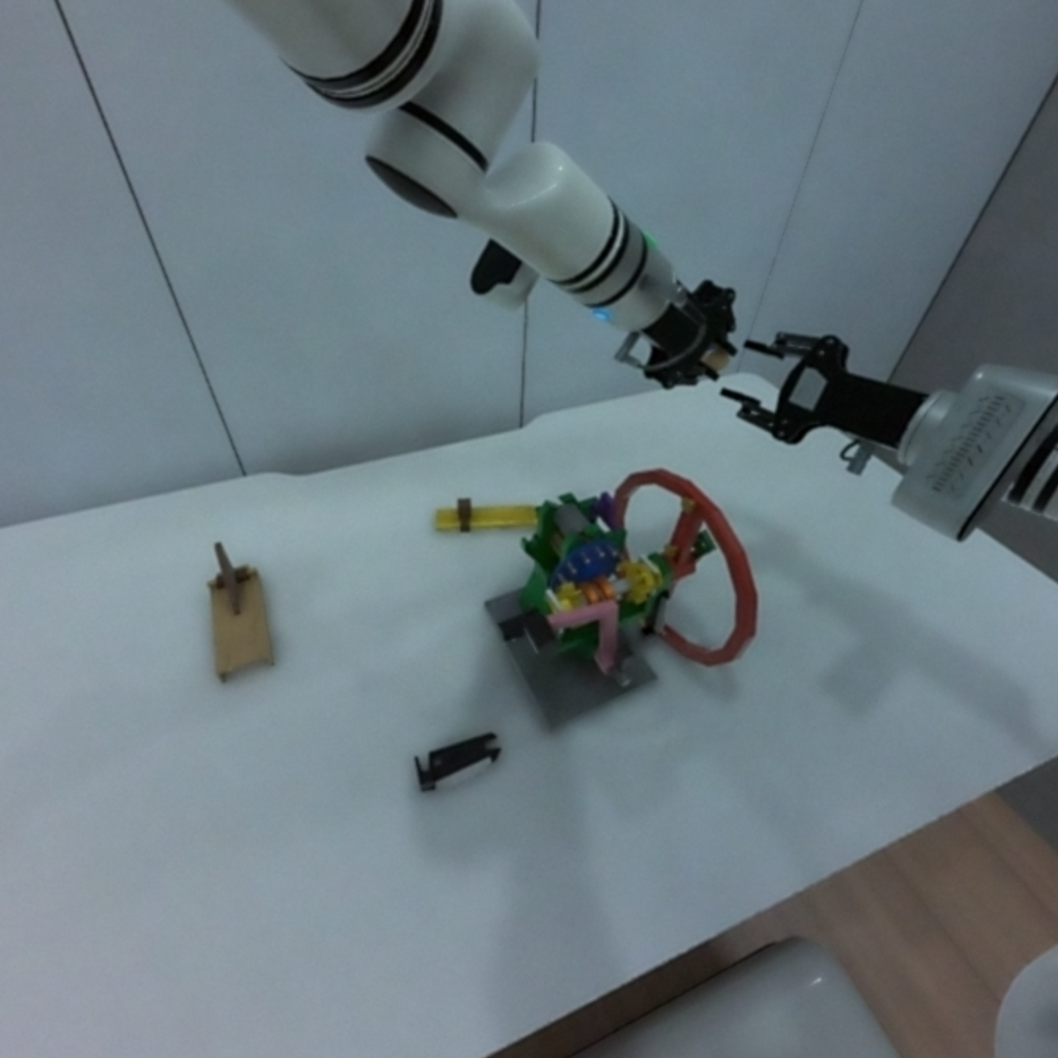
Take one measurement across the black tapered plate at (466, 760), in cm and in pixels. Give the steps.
Physical size ≈ 7.1 cm
Edge pixels: (417, 776), (500, 749)
Size in the image = sqrt((500 - 417)^2 + (776 - 749)^2) = 87 px
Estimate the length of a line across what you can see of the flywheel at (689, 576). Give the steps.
Physical size ≈ 17.2 cm
Edge pixels: (666, 469), (710, 667)
Size in the image = sqrt((710 - 666)^2 + (667 - 469)^2) = 203 px
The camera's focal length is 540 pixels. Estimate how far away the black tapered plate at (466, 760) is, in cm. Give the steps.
Depth = focal length * physical size / size in the image = 540 * 7.1 / 87 = 44.1 cm
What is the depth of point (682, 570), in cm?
46.2
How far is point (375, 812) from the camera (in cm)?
41.7
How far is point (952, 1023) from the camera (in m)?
0.848
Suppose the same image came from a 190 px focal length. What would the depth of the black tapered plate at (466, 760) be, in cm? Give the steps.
Depth = focal length * physical size / size in the image = 190 * 7.1 / 87 = 15.5 cm
